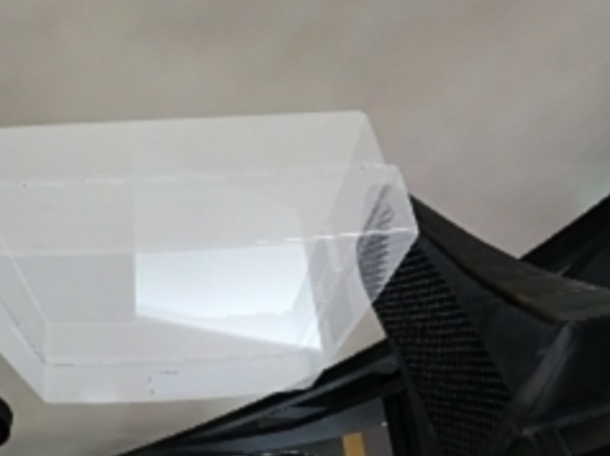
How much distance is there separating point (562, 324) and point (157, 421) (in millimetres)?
441

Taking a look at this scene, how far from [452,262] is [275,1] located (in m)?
0.073

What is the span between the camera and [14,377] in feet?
1.053

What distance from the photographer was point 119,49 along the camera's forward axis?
128 millimetres

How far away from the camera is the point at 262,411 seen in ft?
1.570

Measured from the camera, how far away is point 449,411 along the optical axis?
0.097 metres

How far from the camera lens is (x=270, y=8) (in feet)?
0.419

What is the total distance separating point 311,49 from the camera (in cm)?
14.2

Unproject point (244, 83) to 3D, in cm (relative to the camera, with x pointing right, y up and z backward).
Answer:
(-1.6, 3.8, -14.7)

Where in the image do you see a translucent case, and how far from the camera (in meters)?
[242,298], 0.114 meters

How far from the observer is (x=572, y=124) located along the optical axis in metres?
0.200

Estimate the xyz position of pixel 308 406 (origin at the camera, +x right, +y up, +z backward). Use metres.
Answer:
(0.008, -0.159, -0.494)

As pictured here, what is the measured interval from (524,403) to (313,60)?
0.102 metres

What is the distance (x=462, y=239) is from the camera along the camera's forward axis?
104 millimetres
